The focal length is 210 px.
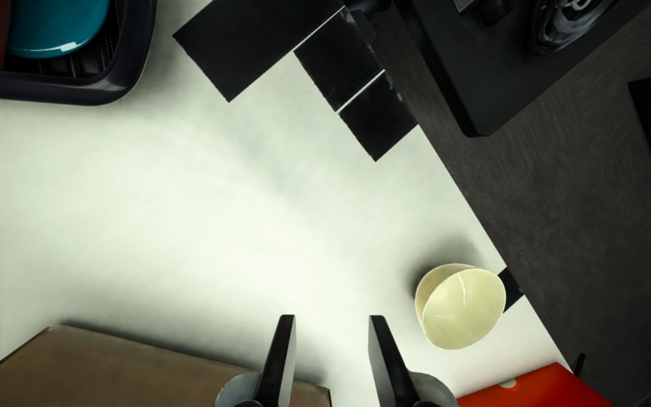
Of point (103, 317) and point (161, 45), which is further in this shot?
point (103, 317)

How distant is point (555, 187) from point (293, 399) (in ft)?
5.548

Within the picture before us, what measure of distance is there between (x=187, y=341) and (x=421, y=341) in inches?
9.22

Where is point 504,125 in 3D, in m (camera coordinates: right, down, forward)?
(0.895, -0.389, 1.053)

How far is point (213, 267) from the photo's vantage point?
0.174 m

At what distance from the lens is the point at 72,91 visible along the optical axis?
11.1cm

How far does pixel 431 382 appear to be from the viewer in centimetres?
6.7

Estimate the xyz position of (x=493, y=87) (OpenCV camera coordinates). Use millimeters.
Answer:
(183, -127, 230)

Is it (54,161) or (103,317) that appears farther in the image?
(103,317)

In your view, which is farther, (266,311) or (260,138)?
(266,311)

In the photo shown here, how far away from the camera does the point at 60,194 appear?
0.144 meters

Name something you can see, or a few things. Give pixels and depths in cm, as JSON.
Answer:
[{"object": "cream bowl", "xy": [456, 297], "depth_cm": 21.9}]

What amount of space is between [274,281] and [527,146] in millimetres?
1482

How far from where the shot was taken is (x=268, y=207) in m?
0.171

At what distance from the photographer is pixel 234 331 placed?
0.190 meters

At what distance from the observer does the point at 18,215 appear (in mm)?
143

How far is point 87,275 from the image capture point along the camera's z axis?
15.8 centimetres

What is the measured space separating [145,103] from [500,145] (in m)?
1.398
